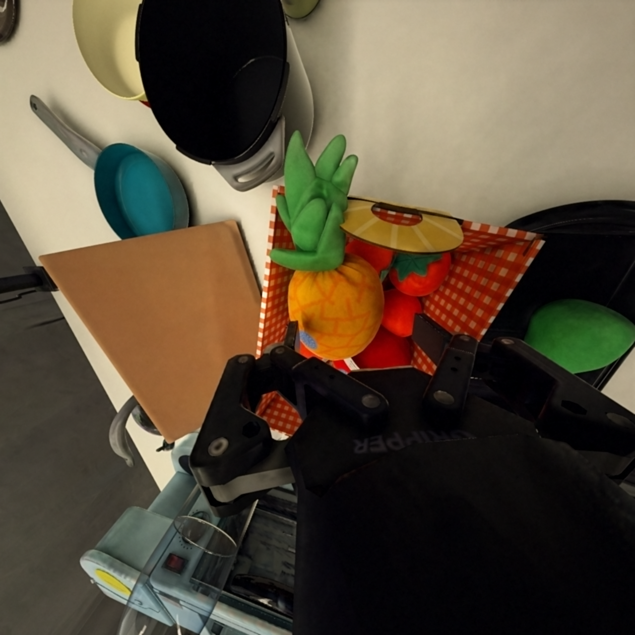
Seen from the camera, the pineapple plush @ 344,325 lies at a depth of 15 centimetres.
The z-distance from the camera to the blue frying pan @ 125,182 is 28 centimetres.
Checking the spot at 38,545 against the spot at 142,64, the farther from the camera turns out to be the spot at 38,545.
Measured in 3D, the distance from the pineapple plush @ 344,325 to the spot at 38,545 is 125 centimetres.
The picture puts the spot at 110,295 at a depth of 22 centimetres.
The spot at 359,176 and the blue frying pan @ 125,182 sit about 30 centimetres from each other.
In terms of distance to the camera, between the spot at 440,260 and the spot at 359,176 the larger belongs to the spot at 359,176.
In camera coordinates, the spot at 583,202 has a depth of 17 centimetres.
